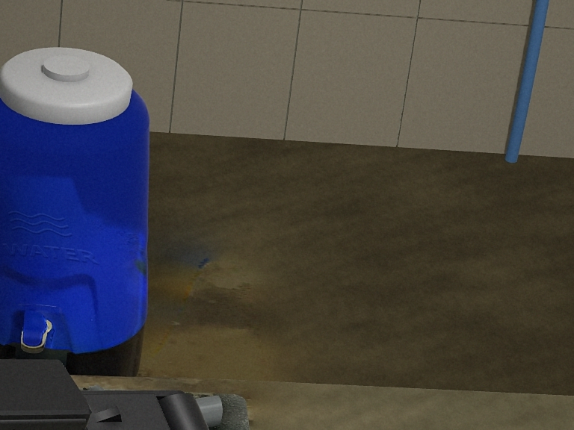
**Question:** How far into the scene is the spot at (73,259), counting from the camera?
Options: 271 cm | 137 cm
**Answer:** 271 cm

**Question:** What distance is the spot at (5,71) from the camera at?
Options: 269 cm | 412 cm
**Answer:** 269 cm

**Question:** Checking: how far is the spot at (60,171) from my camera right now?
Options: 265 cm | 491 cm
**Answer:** 265 cm

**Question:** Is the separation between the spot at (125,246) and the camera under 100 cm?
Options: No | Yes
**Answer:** No

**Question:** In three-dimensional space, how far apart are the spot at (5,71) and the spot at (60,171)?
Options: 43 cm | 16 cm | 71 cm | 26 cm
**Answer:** 16 cm

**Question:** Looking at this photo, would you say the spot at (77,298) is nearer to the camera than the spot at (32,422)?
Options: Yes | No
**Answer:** No

